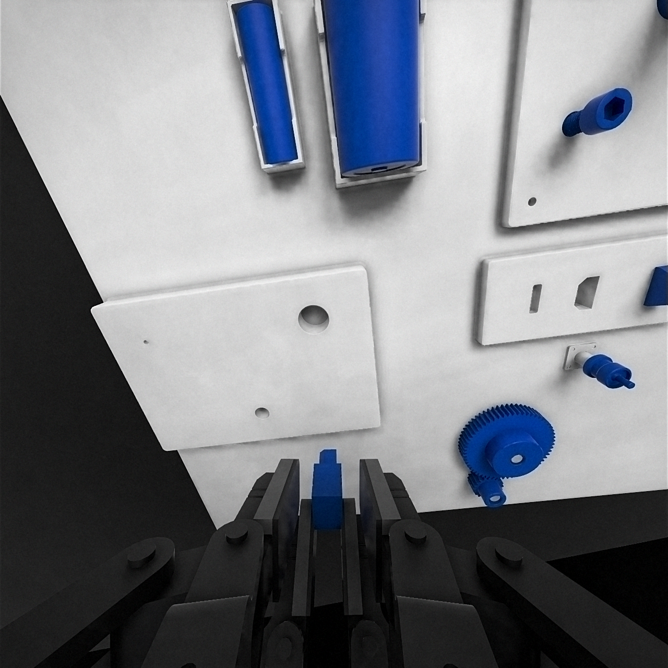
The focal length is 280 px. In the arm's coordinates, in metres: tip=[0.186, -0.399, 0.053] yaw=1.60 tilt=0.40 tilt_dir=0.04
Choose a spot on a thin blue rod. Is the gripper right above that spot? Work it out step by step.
Thin blue rod: pixel (279, 137)
Going straight down, the gripper lands at: (330, 383)
Gap right in the picture ≈ -0.021 m
Gap up in the picture ≈ 0.124 m
Picture right, in the arm's axes = (cos(yaw), sin(yaw)) = (cos(1.60), sin(1.60)) = (-0.029, 1.000)
Picture up, in the arm's axes = (-sin(yaw), cos(yaw)) = (-1.000, -0.029)
Move = gap right × picture right + gap up × picture up = -0.021 × (-0.029, 1.000) + 0.124 × (-1.000, -0.029) = (-0.123, -0.025) m
Goal = tip + move = (0.186, -0.399) + (-0.123, -0.025) = (0.063, -0.424) m
Distance to move = √((-0.123)² + (-0.025)²) = 0.126 m
Lined up (within 0.02 m)? 0.126 ≥ 0.02, so no
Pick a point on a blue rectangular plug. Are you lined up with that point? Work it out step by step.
Blue rectangular plug: pixel (326, 513)
Going straight down, the gripper lands at: (330, 383)
Gap right in the picture ≈ -0.002 m
Gap up in the picture ≈ -0.019 m
Picture right, in the arm's axes = (cos(yaw), sin(yaw)) = (cos(1.60), sin(1.60)) = (-0.029, 1.000)
Picture up, in the arm's axes = (-sin(yaw), cos(yaw)) = (-1.000, -0.029)
Move = gap right × picture right + gap up × picture up = -0.002 × (-0.029, 1.000) + (-0.019) × (-1.000, -0.029) = (0.019, -0.001) m
Goal = tip + move = (0.186, -0.399) + (0.019, -0.001) = (0.205, -0.400) m
Distance to move = √(0.019² + (-0.001)²) = 0.019 m
Lined up (within 0.02 m)? 0.019 < 0.02, so yes
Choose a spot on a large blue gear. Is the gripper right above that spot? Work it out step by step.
Large blue gear: pixel (496, 442)
Going straight down, the gripper lands at: (330, 383)
Gap right in the picture ≈ 0.112 m
Gap up in the picture ≈ -0.047 m
Picture right, in the arm's axes = (cos(yaw), sin(yaw)) = (cos(1.60), sin(1.60)) = (-0.029, 1.000)
Picture up, in the arm's axes = (-sin(yaw), cos(yaw)) = (-1.000, -0.029)
Move = gap right × picture right + gap up × picture up = 0.112 × (-0.029, 1.000) + (-0.047) × (-1.000, -0.029) = (0.044, 0.113) m
Goal = tip + move = (0.186, -0.399) + (0.044, 0.113) = (0.230, -0.286) m
Distance to move = √(0.044² + 0.113²) = 0.121 m
Lined up (within 0.02 m)? 0.121 ≥ 0.02, so no
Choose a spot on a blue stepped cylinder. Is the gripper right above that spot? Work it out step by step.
Blue stepped cylinder: pixel (612, 371)
Going straight down, the gripper lands at: (330, 383)
Gap right in the picture ≈ 0.154 m
Gap up in the picture ≈ 0.017 m
Picture right, in the arm's axes = (cos(yaw), sin(yaw)) = (cos(1.60), sin(1.60)) = (-0.029, 1.000)
Picture up, in the arm's axes = (-sin(yaw), cos(yaw)) = (-1.000, -0.029)
Move = gap right × picture right + gap up × picture up = 0.154 × (-0.029, 1.000) + 0.017 × (-1.000, -0.029) = (-0.021, 0.154) m
Goal = tip + move = (0.186, -0.399) + (-0.021, 0.154) = (0.165, -0.245) m
Distance to move = √((-0.021)² + 0.154²) = 0.155 m
Lined up (within 0.02 m)? 0.155 ≥ 0.02, so no
